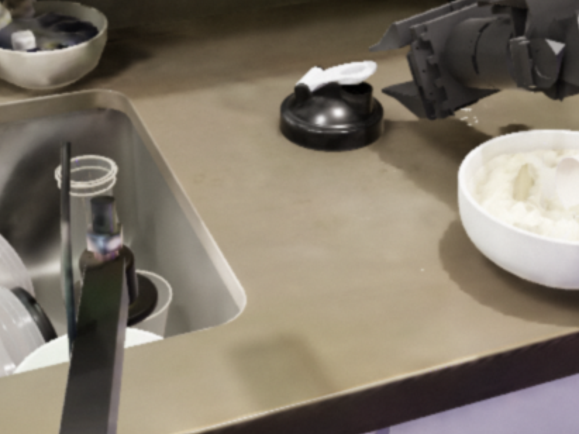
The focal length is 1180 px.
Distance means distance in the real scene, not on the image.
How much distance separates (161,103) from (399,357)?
16.55 inches

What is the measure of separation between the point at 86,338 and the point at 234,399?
0.247m

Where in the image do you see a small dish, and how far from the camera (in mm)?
(52, 61), 1100 mm

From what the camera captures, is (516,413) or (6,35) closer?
(516,413)

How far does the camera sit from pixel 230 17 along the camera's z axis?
1.293 meters

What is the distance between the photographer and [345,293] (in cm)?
86.7

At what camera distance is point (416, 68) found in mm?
966

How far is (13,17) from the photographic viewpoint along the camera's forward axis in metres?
1.180

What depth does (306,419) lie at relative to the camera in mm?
776

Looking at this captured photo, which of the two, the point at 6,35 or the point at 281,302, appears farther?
the point at 6,35

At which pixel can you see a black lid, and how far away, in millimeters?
(334, 109), 1044 millimeters

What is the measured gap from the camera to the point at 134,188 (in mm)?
1199

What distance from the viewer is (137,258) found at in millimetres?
1211

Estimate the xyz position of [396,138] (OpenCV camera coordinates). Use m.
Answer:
(0.097, -0.071, 1.064)

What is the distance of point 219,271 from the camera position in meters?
0.921

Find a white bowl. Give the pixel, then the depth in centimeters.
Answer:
(537,258), 81.8 centimeters

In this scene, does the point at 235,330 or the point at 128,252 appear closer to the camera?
the point at 128,252

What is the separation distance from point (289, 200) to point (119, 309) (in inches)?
16.84

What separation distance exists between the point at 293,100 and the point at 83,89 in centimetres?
21.6

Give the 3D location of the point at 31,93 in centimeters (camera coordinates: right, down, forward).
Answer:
(-24.7, -11.8, 113.4)
